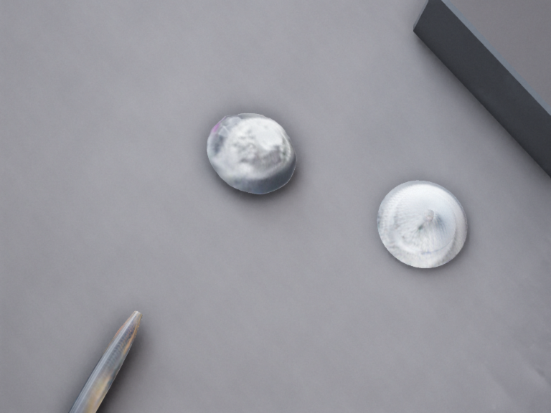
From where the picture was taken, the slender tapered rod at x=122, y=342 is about fifty-seven centimetres away.
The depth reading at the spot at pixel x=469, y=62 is sixty centimetres.
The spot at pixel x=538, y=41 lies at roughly fifty-nine centimetres from the camera.
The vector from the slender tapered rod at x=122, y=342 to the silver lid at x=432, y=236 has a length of eleven centimetres.
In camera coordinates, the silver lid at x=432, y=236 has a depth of fifty-nine centimetres.
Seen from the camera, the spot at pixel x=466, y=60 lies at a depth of sixty-one centimetres.
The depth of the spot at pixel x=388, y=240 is sixty centimetres.
